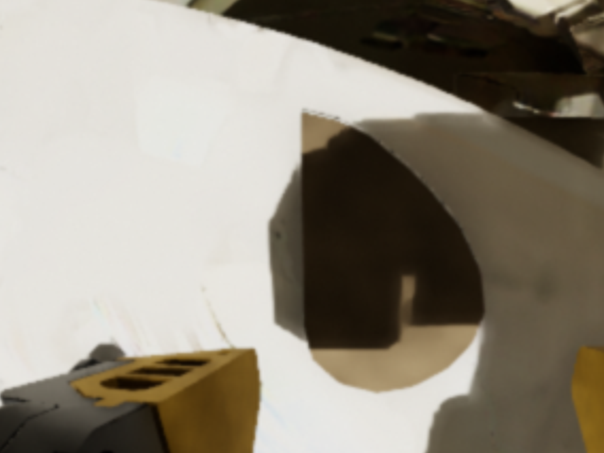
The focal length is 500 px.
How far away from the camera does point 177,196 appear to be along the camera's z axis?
155 mm

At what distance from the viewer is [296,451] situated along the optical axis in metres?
0.173

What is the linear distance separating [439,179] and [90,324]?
0.133 meters

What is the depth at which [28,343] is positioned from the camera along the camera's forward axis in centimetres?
17.9

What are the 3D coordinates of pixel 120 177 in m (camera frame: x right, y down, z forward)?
(-0.060, -0.016, 0.156)

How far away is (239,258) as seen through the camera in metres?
0.157

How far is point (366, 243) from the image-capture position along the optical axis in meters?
0.147

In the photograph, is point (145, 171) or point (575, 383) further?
point (145, 171)

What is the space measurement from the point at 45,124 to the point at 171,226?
59mm

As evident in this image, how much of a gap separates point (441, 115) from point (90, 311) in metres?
0.138

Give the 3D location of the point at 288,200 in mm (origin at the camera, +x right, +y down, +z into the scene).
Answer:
(-4, -8, 150)

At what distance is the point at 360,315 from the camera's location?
0.503 ft

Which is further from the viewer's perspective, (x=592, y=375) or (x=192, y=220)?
(x=192, y=220)

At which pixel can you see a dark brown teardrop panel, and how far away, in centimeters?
[386, 303], 15.1 centimeters

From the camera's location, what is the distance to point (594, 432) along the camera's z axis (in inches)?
3.73

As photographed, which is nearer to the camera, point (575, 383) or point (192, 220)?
point (575, 383)

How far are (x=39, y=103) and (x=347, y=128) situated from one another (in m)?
0.107

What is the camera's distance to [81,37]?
147mm
